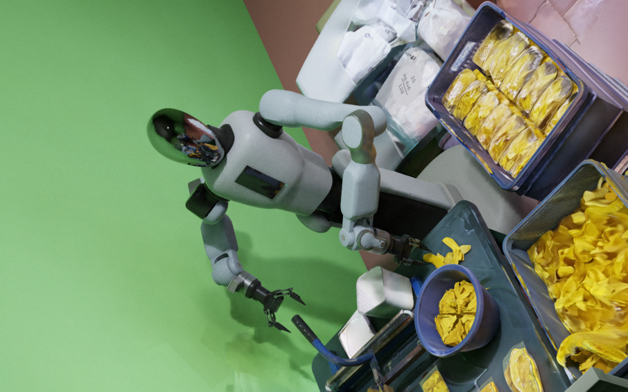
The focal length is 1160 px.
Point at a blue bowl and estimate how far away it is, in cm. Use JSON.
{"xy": [457, 272], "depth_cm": 339.2}
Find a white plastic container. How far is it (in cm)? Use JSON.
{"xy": [385, 286], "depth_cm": 361.6}
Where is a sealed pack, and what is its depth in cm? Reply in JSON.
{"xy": [512, 131], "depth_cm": 360.8}
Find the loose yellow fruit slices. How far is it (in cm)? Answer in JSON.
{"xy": [546, 254], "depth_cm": 348.2}
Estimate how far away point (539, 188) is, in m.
3.52
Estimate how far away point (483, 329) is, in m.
3.31
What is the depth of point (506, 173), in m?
3.62
